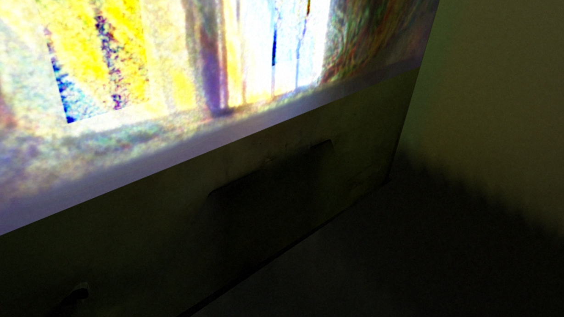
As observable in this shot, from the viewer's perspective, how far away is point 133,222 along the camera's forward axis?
5.029ft

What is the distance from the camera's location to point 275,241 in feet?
7.735

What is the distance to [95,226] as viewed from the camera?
1.417 metres

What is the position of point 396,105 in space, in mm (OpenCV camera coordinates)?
(748, -348, 2596)

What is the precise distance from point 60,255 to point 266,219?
105.7 centimetres

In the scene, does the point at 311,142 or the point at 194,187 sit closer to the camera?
the point at 194,187

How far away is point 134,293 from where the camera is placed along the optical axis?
1729 millimetres

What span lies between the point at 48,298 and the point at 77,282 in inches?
4.05

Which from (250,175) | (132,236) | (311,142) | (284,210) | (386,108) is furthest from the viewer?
(386,108)

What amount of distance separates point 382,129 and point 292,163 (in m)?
0.842

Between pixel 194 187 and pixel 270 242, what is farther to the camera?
pixel 270 242

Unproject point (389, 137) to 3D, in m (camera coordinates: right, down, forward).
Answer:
(0.752, -0.144, 2.765)

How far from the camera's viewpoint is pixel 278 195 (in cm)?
214.7

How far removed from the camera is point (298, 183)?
222.7 centimetres

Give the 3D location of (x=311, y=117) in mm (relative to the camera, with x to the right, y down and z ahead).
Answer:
(150, -210, 2012)

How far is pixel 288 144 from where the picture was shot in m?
1.989

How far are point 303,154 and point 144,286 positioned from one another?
1.001 metres

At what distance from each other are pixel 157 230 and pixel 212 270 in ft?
1.721

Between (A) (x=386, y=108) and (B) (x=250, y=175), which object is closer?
(B) (x=250, y=175)

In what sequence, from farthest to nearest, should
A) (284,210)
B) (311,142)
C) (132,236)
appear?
(284,210) → (311,142) → (132,236)

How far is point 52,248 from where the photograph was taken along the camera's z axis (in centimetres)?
133.7

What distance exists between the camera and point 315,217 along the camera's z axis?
257.0 cm

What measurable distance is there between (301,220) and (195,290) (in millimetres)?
763
